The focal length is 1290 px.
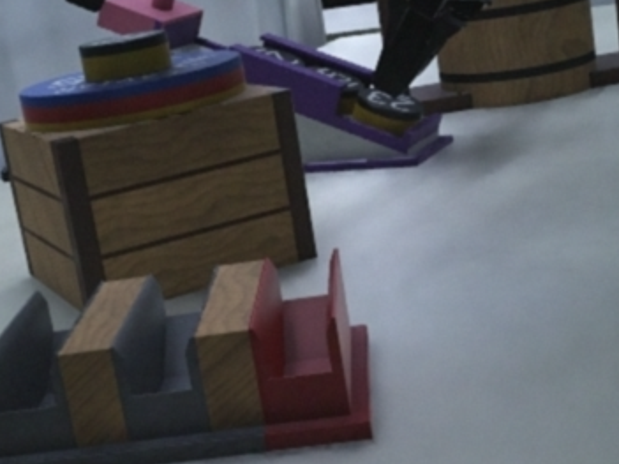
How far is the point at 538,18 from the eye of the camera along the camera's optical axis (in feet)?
3.518

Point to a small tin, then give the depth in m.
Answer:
(147, 48), 0.699 m

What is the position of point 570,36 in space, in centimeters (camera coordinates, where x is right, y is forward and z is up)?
(21.5, 108.7, 16.2)

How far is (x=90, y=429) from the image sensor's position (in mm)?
481

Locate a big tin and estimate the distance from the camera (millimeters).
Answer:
(69, 113), 675 millimeters

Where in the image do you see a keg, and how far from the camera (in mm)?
(526, 59), 1079 mm

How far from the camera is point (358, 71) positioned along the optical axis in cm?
97.8

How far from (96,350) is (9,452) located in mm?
54

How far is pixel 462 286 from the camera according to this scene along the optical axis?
634 millimetres

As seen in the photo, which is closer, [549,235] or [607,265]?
[607,265]

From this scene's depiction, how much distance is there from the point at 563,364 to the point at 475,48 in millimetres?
609

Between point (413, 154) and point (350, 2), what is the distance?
1.476 m

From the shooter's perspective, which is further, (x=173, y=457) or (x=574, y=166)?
(x=574, y=166)

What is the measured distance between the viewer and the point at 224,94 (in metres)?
0.698

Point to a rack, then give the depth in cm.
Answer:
[154,406], 47.7 cm

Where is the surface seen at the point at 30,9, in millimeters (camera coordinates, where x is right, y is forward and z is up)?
(-265, 1214, 212)

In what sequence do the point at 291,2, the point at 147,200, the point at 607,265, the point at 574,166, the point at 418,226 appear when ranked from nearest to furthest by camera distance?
the point at 607,265, the point at 147,200, the point at 418,226, the point at 574,166, the point at 291,2

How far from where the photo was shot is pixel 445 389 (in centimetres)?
51.0

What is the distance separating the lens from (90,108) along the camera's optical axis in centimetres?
67.0

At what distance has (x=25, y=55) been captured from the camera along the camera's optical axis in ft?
3.969

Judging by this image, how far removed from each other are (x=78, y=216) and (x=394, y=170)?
1.048 feet
